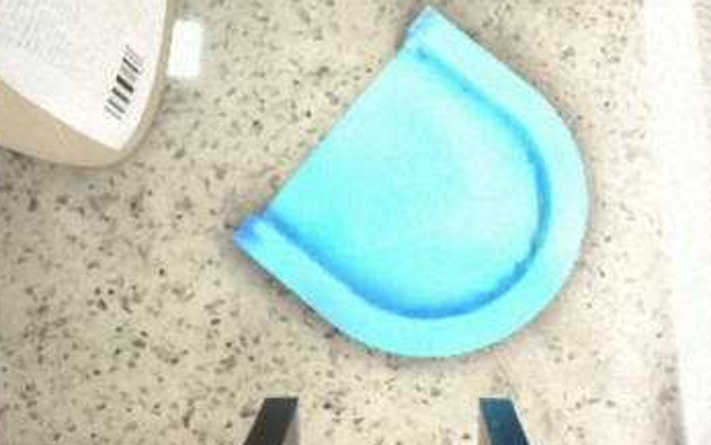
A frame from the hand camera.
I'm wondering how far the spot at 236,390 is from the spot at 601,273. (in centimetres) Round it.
14 centimetres
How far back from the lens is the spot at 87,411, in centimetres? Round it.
30 centimetres
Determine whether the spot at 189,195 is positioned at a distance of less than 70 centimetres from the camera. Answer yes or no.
yes
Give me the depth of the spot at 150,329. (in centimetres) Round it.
30 centimetres
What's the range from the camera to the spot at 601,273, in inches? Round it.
12 inches
